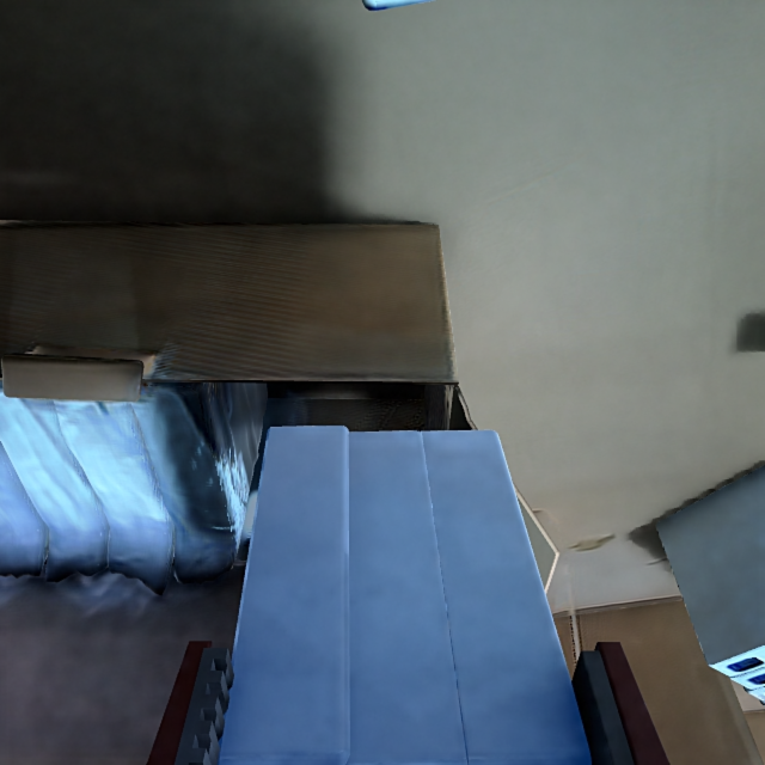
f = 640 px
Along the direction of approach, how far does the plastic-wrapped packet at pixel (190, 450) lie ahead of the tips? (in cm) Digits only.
9.4

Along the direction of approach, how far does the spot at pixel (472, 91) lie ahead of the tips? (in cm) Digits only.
17.3

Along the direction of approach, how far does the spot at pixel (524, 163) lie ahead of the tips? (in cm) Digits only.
17.6

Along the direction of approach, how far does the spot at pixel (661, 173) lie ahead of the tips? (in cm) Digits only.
17.6

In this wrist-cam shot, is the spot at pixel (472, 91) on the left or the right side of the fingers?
right

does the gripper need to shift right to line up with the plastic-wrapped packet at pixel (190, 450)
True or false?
False

